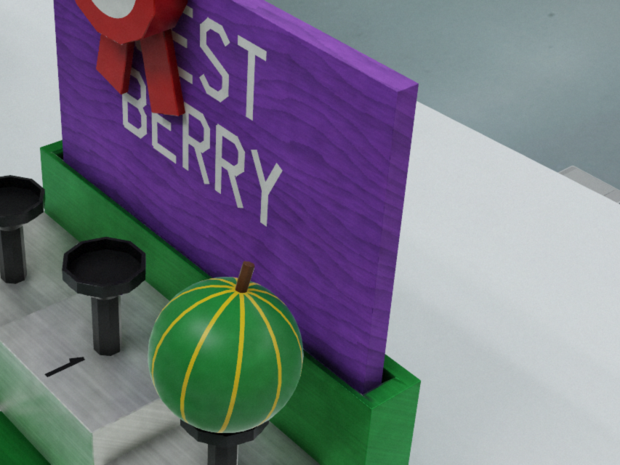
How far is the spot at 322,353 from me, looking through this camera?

33.8 cm

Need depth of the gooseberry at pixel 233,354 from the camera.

29.4 cm

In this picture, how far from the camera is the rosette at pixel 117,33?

33.6 cm

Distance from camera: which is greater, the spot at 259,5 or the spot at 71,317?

the spot at 71,317

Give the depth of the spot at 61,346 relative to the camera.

36.5 cm

